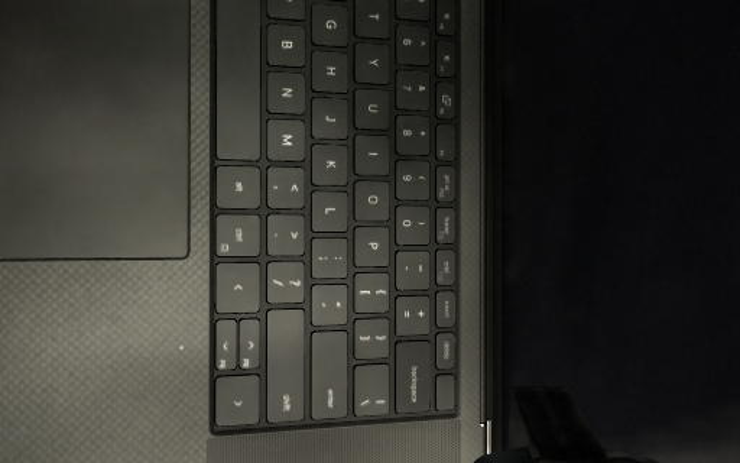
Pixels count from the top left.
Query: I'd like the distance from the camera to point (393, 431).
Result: 304 mm
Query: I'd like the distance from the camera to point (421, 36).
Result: 309 mm
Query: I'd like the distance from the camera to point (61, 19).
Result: 269 mm
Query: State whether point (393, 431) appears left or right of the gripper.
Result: Left
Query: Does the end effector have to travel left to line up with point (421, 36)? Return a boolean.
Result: True
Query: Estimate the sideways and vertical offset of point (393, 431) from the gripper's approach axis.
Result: 32 mm left / 64 mm down
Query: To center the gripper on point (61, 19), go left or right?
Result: Left
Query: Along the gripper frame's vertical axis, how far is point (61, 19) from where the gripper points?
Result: 103 mm up
